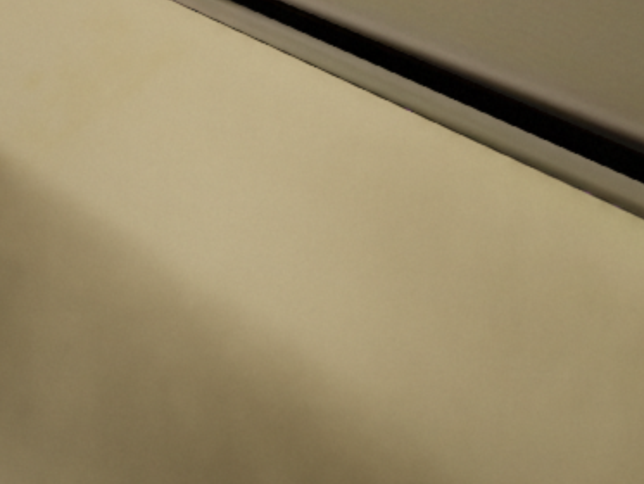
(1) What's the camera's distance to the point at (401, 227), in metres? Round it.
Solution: 0.18
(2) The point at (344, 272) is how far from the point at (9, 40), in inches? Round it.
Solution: 6
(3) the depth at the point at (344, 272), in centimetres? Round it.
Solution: 18
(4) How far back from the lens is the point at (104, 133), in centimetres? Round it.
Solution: 22
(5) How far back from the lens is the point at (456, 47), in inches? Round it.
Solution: 7
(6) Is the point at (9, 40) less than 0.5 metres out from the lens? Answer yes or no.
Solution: yes
